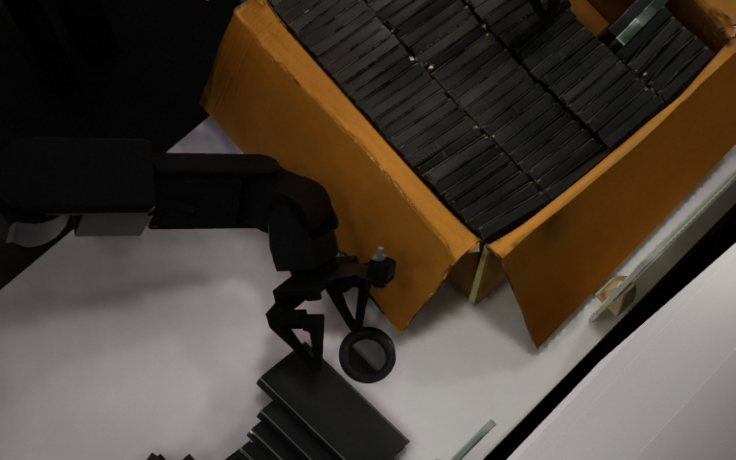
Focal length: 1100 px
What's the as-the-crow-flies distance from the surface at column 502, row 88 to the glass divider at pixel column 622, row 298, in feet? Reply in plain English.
The real-world distance between the surface at column 502, row 88 and the glass divider at pixel column 622, row 298 is approximately 1.0 feet.

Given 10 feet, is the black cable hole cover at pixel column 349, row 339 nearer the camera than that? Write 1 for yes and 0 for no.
1

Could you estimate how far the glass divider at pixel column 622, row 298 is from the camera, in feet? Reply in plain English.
The glass divider at pixel column 622, row 298 lies at roughly 4.6 feet from the camera.

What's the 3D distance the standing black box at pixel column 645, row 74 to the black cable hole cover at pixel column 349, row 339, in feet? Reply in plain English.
The estimated distance from the black cable hole cover at pixel column 349, row 339 to the standing black box at pixel column 645, row 74 is 1.6 feet.

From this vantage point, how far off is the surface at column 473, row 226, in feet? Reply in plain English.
The z-distance from the camera to the surface at column 473, row 226 is 4.2 feet.

